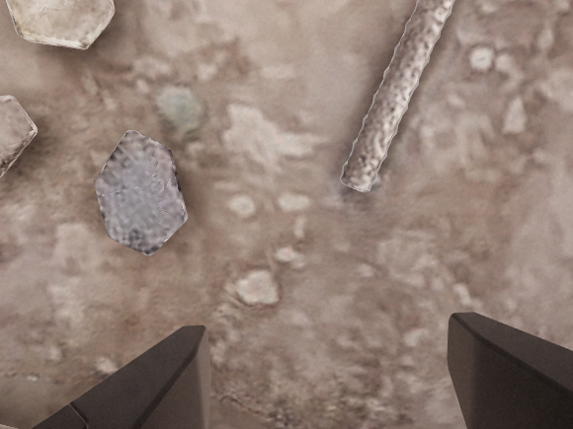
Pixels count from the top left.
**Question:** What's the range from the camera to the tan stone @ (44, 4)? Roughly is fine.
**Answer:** ~16 cm.

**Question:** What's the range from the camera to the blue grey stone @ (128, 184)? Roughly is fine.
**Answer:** ~17 cm.

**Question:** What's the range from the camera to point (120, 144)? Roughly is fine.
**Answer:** ~17 cm.

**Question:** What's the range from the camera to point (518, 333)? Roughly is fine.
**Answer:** ~9 cm.

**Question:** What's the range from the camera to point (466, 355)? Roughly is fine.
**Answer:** ~10 cm.

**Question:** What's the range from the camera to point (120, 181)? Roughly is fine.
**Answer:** ~17 cm.

